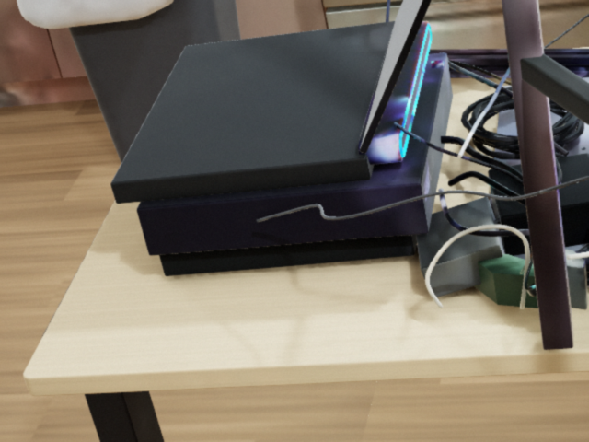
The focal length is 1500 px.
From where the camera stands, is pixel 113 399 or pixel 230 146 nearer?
pixel 230 146

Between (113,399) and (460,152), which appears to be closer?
(460,152)

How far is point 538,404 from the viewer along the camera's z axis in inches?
104.39

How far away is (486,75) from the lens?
1.999m

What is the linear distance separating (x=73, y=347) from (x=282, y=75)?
435 mm

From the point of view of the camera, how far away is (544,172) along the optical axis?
137.9 centimetres

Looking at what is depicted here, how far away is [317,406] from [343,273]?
113.2 cm

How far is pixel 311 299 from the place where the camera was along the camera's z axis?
164.2 cm

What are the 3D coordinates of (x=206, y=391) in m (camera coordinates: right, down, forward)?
(-0.169, 0.327, 2.876)

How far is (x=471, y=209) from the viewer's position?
1.640m

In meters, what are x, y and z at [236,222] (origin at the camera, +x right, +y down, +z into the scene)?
(-0.064, 0.002, 1.662)

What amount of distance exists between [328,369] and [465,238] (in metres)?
0.207

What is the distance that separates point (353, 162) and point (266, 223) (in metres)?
0.123

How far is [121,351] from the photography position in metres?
1.628

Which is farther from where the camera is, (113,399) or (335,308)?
(113,399)

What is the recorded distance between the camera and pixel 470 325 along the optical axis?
5.064 ft

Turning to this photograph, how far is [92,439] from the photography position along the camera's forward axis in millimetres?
2816
